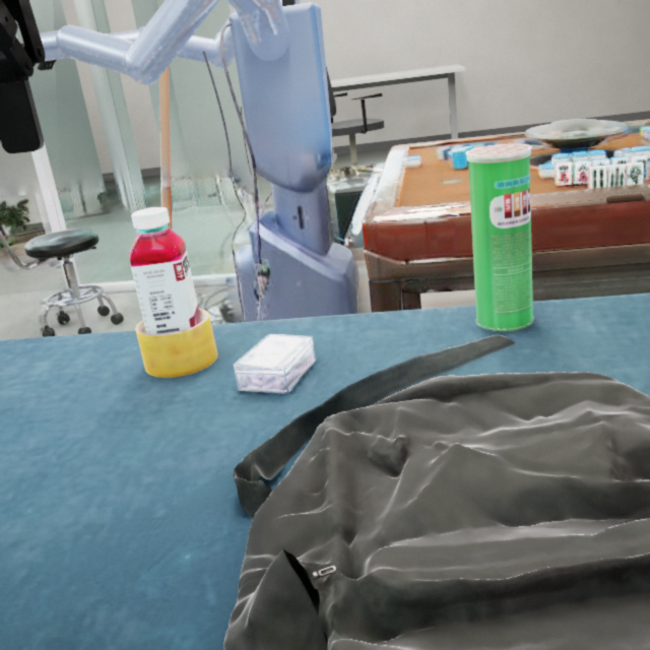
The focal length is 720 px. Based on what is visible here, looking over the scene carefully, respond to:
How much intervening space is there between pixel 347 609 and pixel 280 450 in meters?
0.22

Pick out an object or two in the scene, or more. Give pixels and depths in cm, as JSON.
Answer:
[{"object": "red bottle", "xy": [171, 302], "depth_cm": 81.8}, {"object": "green chip can", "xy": [496, 249], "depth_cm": 80.6}, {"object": "yellow tape roll", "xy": [163, 359], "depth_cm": 83.0}]

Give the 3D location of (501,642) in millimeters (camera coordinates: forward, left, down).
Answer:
(398, -97, 174)

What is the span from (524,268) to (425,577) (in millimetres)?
473

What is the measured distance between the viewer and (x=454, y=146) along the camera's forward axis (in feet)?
7.12

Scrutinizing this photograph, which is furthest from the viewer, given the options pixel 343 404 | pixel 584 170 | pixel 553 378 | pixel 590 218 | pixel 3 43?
pixel 584 170

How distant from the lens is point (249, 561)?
1.565 ft

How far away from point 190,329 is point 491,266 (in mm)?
348

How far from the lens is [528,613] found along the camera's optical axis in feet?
1.36

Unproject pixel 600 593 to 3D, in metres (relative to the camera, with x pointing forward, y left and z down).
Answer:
(0.413, -0.157, 0.153)

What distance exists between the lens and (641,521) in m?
0.44

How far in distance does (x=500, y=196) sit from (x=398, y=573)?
0.47 meters

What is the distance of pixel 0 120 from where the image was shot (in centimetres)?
40.4

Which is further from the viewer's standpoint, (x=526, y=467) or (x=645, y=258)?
(x=645, y=258)

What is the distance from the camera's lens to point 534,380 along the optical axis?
636 millimetres

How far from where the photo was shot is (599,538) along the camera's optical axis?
436 mm

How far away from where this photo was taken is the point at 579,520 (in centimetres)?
48.7

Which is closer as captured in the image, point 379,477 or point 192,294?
point 379,477
